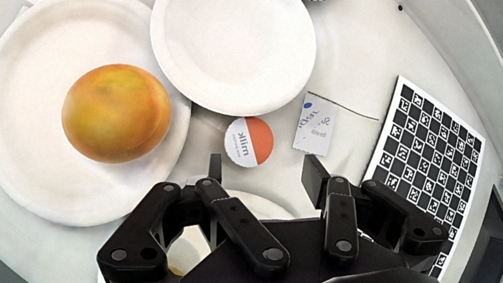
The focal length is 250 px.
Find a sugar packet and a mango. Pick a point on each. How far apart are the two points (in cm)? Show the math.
Sugar packet: pixel (313, 141), depth ≈ 25.6 cm
Mango: pixel (127, 103), depth ≈ 16.0 cm
Gap across the image ≈ 15.9 cm
Depth gap = 25.6 - 16.0 = 9.6 cm
Distance = √(gap across the image² + depth gap²) = √(15.9² + 9.6²) = 18.6 cm
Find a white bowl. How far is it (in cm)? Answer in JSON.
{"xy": [216, 19], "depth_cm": 24.3}
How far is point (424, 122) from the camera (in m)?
0.28
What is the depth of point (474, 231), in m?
0.35
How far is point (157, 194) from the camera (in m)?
0.11
